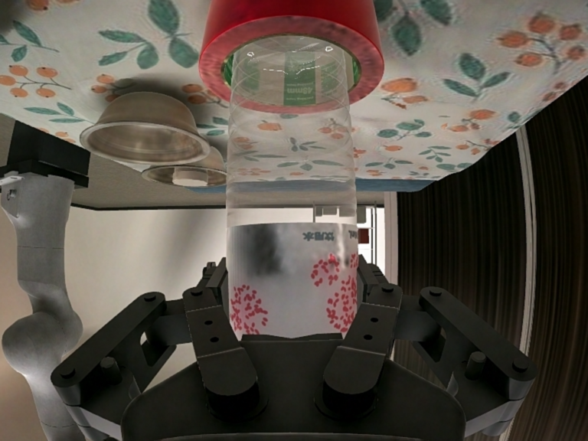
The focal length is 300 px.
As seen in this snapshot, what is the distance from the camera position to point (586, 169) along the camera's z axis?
0.283 m

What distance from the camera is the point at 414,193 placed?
1.164 metres

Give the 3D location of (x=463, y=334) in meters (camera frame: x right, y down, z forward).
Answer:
(0.052, 0.035, 0.079)

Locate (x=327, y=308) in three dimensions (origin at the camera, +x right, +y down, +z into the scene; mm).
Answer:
(13, 35, 117)

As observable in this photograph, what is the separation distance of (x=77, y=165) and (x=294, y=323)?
623 mm

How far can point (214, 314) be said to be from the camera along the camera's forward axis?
8.8cm

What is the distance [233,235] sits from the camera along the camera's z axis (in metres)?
0.130

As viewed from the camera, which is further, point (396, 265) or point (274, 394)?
point (396, 265)

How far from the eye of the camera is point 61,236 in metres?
0.488

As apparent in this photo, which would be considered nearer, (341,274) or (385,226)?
(341,274)

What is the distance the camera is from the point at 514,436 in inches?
18.49

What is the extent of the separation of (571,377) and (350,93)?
0.511m

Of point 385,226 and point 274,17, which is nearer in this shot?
point 274,17

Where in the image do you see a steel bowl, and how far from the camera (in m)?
[128,127], 0.295 m

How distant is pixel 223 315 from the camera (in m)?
0.088

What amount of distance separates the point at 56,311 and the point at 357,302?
2.133ft

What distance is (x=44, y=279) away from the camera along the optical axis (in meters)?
0.437

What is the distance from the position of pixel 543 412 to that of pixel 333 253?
609 millimetres
